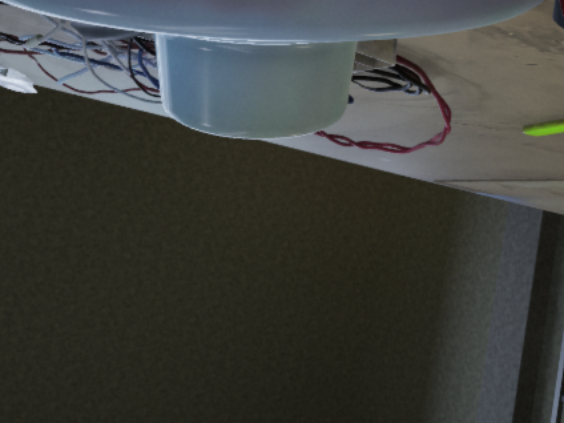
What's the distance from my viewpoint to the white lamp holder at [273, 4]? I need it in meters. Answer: Around 0.118 meters.
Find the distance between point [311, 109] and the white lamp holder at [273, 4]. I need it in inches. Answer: Around 2.0 inches.
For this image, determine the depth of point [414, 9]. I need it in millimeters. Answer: Around 124 millimeters.
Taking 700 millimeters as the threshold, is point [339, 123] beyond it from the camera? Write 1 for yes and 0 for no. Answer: 1
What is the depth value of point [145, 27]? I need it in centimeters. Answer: Around 12.2 centimeters.
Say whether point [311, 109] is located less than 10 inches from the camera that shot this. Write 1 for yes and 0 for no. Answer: 1
